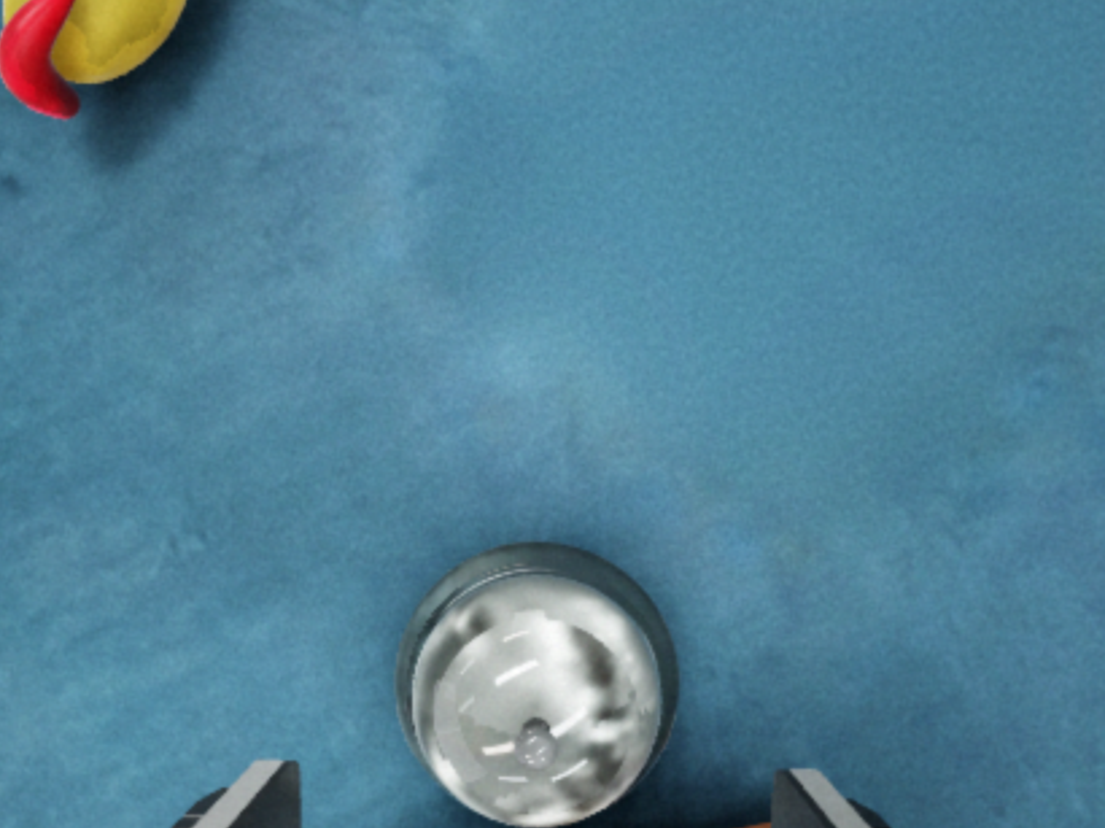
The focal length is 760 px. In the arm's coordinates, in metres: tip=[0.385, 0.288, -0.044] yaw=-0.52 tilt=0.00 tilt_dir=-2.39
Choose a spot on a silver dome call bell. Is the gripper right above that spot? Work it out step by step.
Silver dome call bell: pixel (510, 699)
Spot straight below the gripper: (536, 753)
Offset right in the picture: about -0.007 m
Offset up in the picture: about 0.008 m
Picture right, in the arm's axes = (cos(yaw), sin(yaw)) = (cos(-0.52), sin(-0.52)) = (0.868, -0.497)
Picture up, in the arm's axes = (-sin(yaw), cos(yaw)) = (0.497, 0.868)
Move = offset right * picture right + offset up * picture up = -0.007 * (0.868, -0.497) + 0.008 * (0.497, 0.868) = (-0.002, 0.010) m
New position = tip + move = (0.385, 0.288) + (-0.002, 0.010) = (0.383, 0.298) m
Length of the move = sqrt((-0.002)^2 + 0.010^2) = 0.010 m
Lined up (within 0.02 m)? 0.010 < 0.02, so yes
